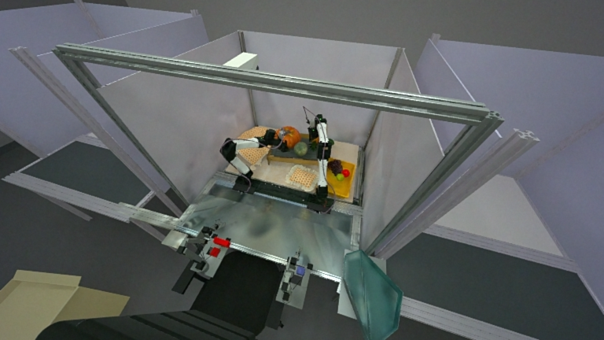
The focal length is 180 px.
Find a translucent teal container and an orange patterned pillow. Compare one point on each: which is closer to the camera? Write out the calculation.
Translucent teal container: at (380, 315), depth ≈ 94.3 cm
Orange patterned pillow: at (306, 175), depth ≈ 150.1 cm
Comparison: 94.3 < 150.1
Answer: translucent teal container
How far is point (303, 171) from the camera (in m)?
1.55
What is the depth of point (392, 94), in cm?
45.0
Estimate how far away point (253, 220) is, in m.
1.27
